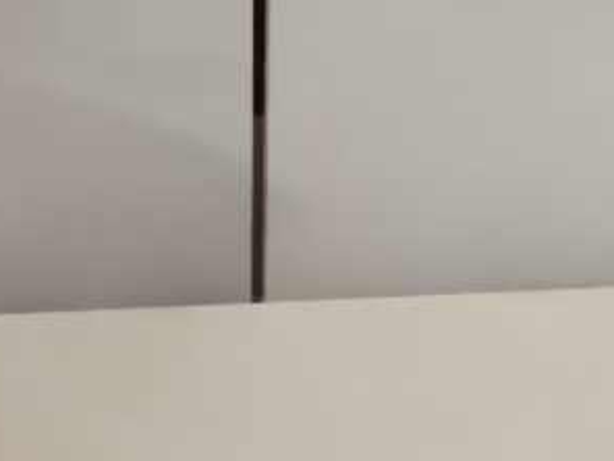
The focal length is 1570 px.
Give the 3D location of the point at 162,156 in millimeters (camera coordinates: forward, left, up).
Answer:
(455, 42, 21)

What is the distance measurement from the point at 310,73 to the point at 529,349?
0.106 m

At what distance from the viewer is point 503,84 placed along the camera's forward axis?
1.501ft

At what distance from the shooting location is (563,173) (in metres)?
0.479

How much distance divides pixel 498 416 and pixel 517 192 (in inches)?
2.89

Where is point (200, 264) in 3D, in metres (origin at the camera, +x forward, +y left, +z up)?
(0.478, 0.033, -0.010)

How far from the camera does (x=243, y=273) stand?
1.582ft

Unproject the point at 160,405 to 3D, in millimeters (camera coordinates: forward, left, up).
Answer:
(444, 42, -50)

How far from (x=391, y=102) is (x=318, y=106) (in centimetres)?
2.1

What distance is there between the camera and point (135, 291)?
0.482 m

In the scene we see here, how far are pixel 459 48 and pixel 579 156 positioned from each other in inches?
2.20

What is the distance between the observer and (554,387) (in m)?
0.457

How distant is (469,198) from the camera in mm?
479

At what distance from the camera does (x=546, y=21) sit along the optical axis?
448 millimetres

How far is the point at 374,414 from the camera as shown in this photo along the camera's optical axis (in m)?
0.445

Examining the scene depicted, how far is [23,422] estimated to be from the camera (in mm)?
436

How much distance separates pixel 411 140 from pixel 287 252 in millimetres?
52
